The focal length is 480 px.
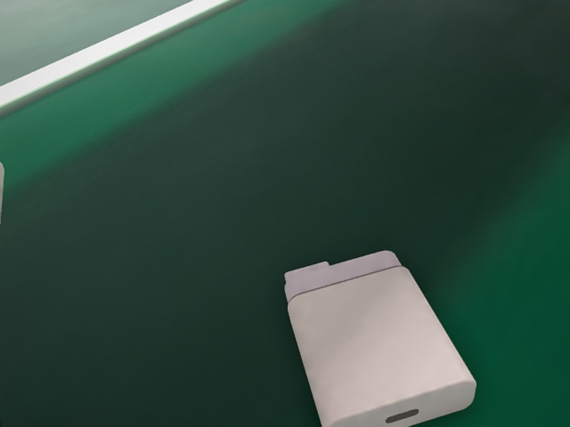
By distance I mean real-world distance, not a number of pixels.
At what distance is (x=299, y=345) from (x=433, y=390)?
3.8cm

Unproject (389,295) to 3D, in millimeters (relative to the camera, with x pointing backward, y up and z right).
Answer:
(-142, -24, 31)

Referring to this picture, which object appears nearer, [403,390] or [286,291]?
[403,390]

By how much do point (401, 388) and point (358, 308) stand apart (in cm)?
2.7

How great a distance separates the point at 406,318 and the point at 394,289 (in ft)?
0.036

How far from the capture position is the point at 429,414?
0.126 metres

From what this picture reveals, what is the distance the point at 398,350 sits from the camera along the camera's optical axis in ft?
0.420

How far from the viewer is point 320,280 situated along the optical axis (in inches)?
5.96

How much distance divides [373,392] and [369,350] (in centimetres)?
1.2

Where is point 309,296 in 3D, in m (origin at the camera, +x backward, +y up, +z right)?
(-0.146, -0.025, 0.007)

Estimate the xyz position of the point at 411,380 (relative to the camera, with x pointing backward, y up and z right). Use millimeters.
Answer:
(-121, -42, 31)

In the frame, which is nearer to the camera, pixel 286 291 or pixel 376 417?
pixel 376 417

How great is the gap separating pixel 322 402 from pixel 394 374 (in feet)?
0.064

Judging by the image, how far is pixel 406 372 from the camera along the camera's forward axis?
123 millimetres

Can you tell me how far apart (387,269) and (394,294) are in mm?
10

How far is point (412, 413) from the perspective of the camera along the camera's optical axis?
12.3 cm

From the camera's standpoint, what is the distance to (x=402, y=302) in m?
0.139

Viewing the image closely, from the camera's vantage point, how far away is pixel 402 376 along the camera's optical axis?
122 millimetres

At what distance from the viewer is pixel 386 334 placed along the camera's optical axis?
0.433ft

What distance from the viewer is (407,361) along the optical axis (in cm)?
12.5

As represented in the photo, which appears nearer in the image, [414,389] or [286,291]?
[414,389]
